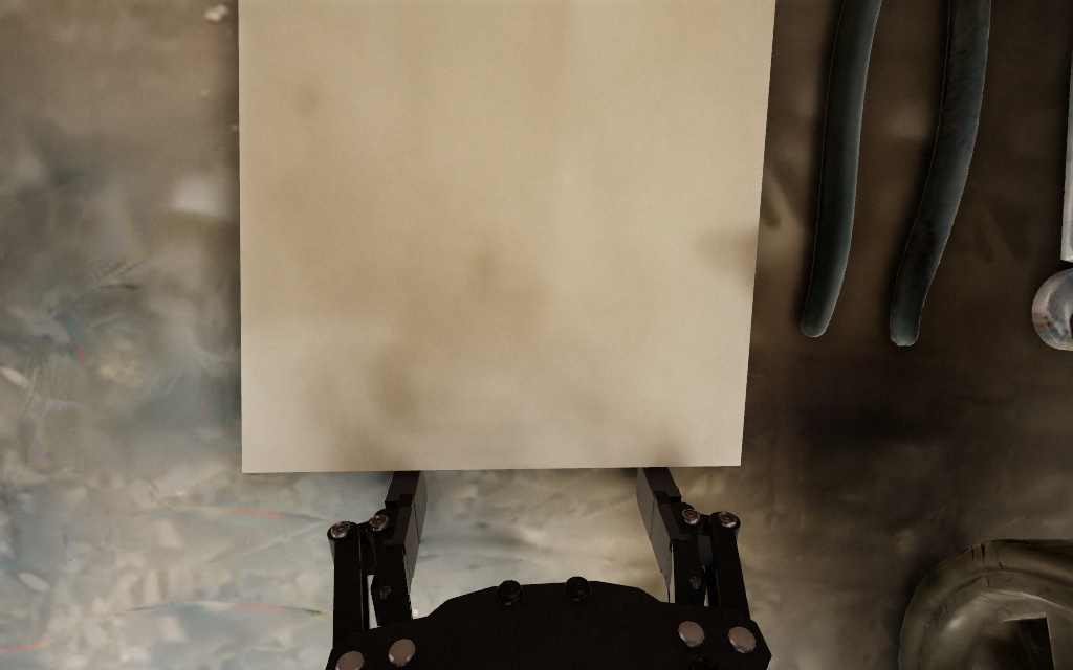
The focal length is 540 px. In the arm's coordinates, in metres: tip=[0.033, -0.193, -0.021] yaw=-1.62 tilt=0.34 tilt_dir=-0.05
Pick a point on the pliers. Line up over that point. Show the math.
Pliers: pixel (949, 142)
Spot straight below the gripper: (531, 471)
Offset right in the image ≈ 0.137 m
Offset up in the image ≈ 0.111 m
Image right, in the arm's axes = (cos(yaw), sin(yaw)) = (cos(-1.62), sin(-1.62)) = (-0.049, -0.999)
Image up, in the arm's axes = (-sin(yaw), cos(yaw)) = (0.999, -0.049)
Move = offset right × image right + offset up × image up = 0.137 × (-0.049, -0.999) + 0.111 × (0.999, -0.049) = (0.104, -0.142) m
New position = tip + move = (0.033, -0.193) + (0.104, -0.142) = (0.137, -0.335) m
Length of the move = √(0.104² + (-0.142)²) = 0.176 m
Lined up before the move (within 0.02 m)? 0.176 ≥ 0.02, so no
